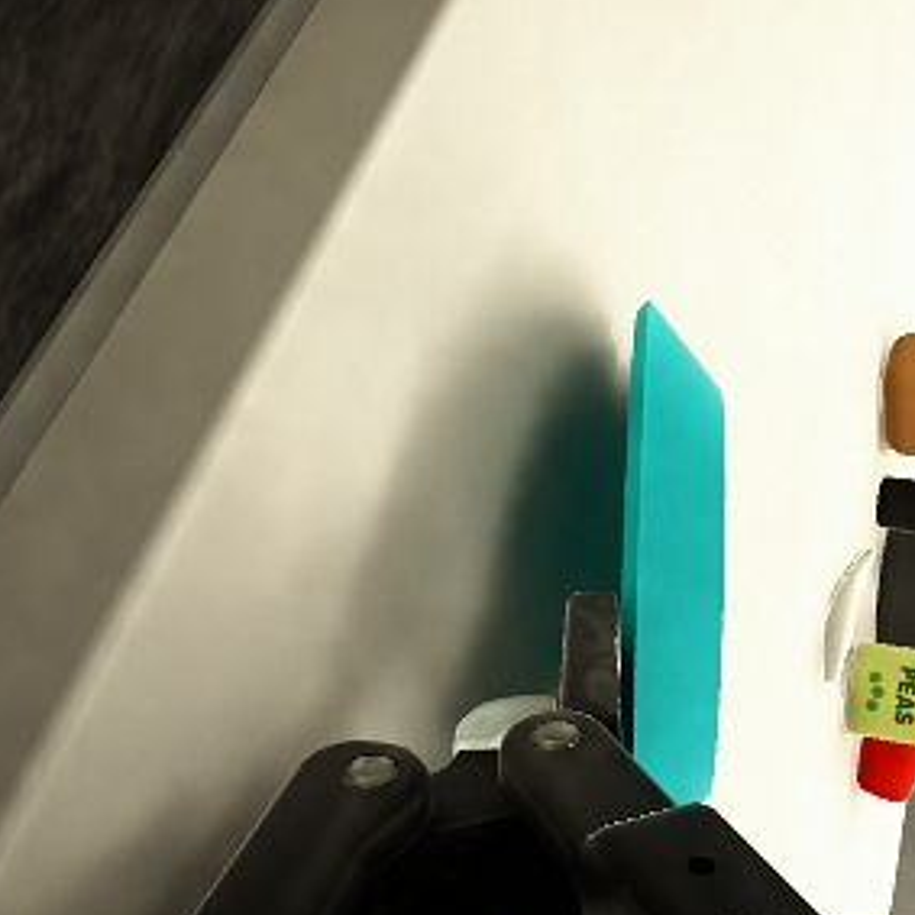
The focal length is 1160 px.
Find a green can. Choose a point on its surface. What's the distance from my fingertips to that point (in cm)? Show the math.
Where the fingertips would meet: pixel (820, 632), depth ≈ 17.1 cm
Green can: pixel (903, 677), depth ≈ 55.6 cm
Forward = object depth - fingertip depth = 55.6 - 17.1 = 38.5 cm
Right of the fingertips ≈ 11.8 cm
Down from the fingertips ≈ 6.8 cm
Distance = √(forward² + right² + down²) = √(38.5² + 11.8² + 6.8²) = 40.8 cm
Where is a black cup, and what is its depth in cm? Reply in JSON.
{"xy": [903, 505], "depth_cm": 59.6}
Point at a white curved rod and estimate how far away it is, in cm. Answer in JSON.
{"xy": [845, 599], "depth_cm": 49.0}
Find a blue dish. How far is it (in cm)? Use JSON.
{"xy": [674, 735], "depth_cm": 15.7}
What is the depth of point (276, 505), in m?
0.12
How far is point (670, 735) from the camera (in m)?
0.16
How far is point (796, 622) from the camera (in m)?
0.43
